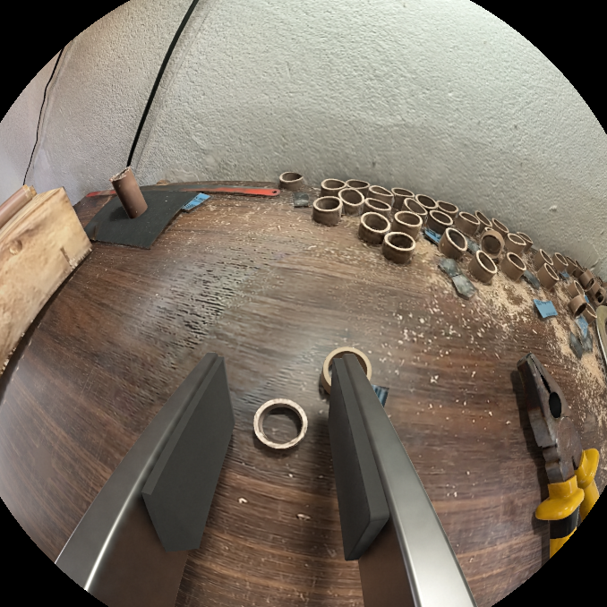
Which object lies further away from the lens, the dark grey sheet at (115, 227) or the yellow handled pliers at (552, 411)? dark grey sheet
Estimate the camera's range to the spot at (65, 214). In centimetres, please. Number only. 12.0
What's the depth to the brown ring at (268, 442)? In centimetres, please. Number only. 7.9
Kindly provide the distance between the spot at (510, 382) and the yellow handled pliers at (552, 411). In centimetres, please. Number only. 3.4
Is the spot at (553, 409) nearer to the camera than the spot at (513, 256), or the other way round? spot at (553, 409)
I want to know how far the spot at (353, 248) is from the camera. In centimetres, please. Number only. 15.2
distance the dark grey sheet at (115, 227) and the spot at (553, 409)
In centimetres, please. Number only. 34.9
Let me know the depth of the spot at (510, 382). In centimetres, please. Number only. 9.9
